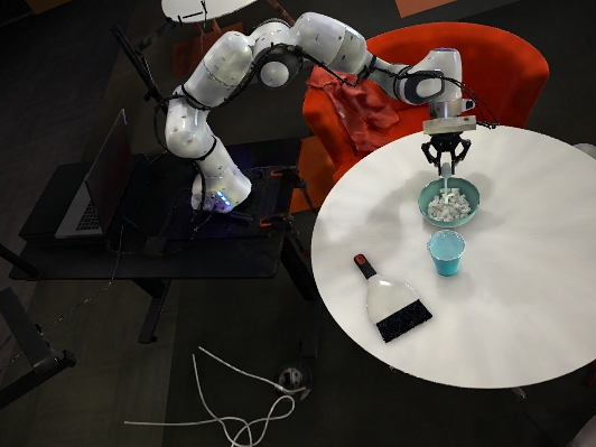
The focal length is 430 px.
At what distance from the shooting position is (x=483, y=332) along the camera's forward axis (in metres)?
1.130

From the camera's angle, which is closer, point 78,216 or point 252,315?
point 78,216

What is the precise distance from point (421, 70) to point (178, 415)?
1789 millimetres

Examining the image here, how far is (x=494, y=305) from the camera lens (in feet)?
3.813

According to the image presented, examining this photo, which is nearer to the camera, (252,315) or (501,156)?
(501,156)

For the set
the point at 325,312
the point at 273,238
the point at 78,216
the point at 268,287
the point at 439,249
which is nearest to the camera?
the point at 439,249

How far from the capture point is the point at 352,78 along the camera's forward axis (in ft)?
6.209

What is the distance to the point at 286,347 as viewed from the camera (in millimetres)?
2059

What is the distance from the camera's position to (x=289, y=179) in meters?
1.530

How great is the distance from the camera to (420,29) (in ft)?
6.325

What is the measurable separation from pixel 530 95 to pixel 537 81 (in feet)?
0.205

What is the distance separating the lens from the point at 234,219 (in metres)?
1.469

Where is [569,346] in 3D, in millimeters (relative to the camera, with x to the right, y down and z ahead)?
(640, 291, 1058)

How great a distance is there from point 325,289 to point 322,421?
0.798 metres

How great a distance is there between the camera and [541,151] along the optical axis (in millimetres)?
1402

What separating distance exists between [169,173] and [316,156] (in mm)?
1215

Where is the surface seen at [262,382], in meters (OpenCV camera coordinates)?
(-0.164, 0.731, 1.991)

